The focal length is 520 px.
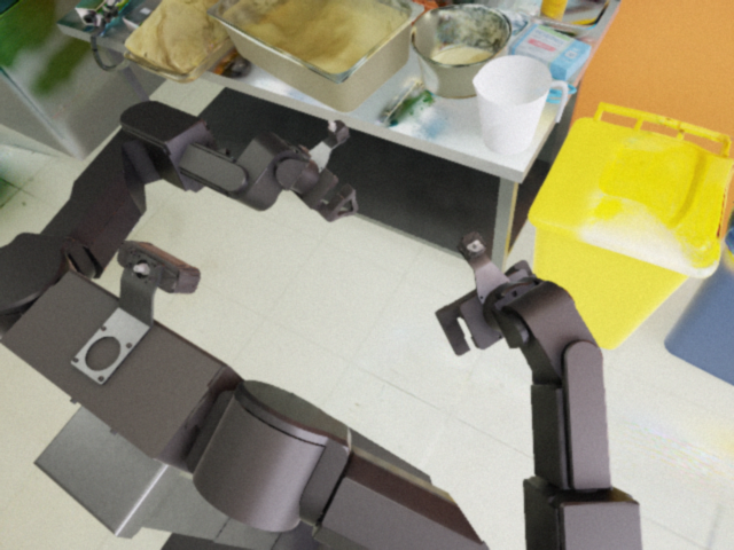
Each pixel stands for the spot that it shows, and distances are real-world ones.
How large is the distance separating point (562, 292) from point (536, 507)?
8.95 inches

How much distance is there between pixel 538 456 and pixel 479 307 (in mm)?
184

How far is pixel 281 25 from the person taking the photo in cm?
152.9

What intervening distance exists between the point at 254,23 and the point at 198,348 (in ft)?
4.098

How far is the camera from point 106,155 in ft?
2.766

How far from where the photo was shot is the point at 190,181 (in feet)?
2.837

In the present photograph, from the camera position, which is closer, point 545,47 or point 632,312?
point 545,47

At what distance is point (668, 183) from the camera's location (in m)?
1.312

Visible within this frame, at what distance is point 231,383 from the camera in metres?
0.559

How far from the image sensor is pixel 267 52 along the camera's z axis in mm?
1344

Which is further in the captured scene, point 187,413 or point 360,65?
point 360,65

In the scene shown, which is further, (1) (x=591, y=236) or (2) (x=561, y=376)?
(1) (x=591, y=236)

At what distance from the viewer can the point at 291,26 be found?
153.2 centimetres

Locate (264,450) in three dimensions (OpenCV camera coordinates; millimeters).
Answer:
(-96, 164, 485)

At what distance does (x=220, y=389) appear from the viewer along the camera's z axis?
0.546 meters

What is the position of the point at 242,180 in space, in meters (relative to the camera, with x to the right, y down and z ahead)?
(-0.180, -0.137, 0.752)

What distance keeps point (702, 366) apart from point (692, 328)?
0.218m
